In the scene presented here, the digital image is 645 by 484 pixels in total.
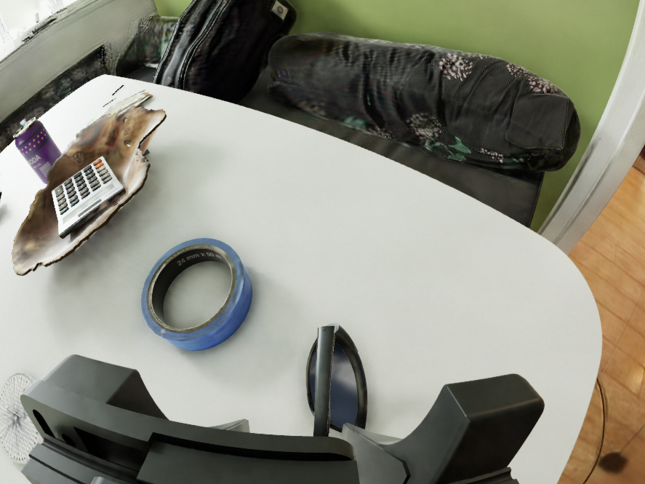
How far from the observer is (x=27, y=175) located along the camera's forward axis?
0.443 m

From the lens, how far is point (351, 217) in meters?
0.282

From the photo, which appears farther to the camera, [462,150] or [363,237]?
[462,150]

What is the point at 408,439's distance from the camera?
0.060 metres

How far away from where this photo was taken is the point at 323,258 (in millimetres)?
258

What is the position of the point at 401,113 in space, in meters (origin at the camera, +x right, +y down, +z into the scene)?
(0.196, -0.315, 0.676)

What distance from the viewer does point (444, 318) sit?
0.217 meters

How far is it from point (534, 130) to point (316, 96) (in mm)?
563

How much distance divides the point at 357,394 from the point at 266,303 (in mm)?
102

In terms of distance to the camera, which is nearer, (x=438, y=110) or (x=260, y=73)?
(x=438, y=110)

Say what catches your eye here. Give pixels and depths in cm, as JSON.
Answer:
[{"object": "blue tape roll", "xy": [149, 295], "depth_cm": 21.9}, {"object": "black sunglasses", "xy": [335, 391], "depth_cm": 18.6}, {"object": "grey calculator", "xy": [96, 196], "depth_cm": 29.2}, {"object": "purple soda can", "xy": [30, 148], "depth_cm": 32.3}, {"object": "dark floral cushion", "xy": [533, 129], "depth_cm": 45.0}]

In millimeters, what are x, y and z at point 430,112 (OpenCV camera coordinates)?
(256, -304, 635)

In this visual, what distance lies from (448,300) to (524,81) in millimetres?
533

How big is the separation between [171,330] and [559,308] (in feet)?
1.068

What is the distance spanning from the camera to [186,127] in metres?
0.419

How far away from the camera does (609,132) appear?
0.440 meters

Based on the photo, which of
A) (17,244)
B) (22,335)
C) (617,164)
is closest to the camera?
(22,335)

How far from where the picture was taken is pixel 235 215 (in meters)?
0.297
